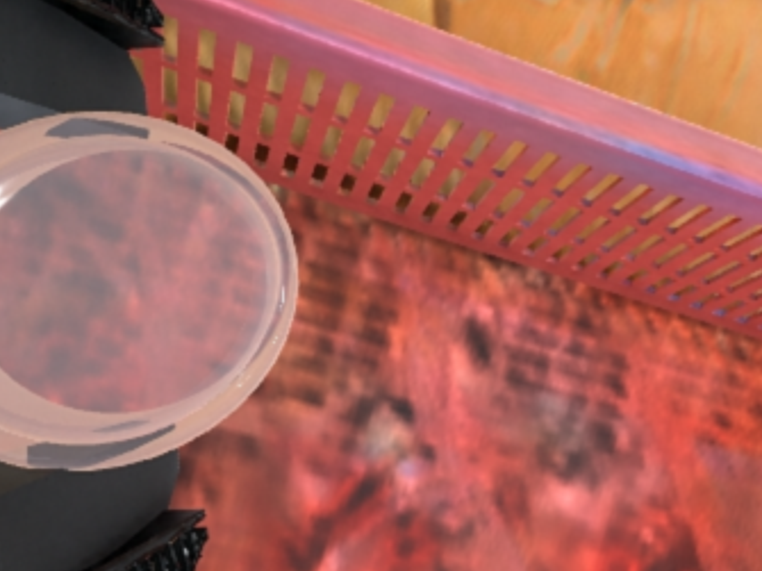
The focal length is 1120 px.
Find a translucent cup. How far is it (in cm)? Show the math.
Position in the image: (108, 351)
Endpoints: (84, 112), (84, 470)
Size in pixels = 470 - 112 = 358 px
Actual size ≈ 4.7 cm
Depth = focal length · actual size / size in pixels = 1120 · 4.7 / 358 = 14.7 cm
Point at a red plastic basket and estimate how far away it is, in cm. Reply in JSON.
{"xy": [497, 553], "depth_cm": 37.9}
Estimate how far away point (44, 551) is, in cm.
14.2
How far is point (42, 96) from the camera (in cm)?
14.8
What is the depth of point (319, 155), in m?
0.323
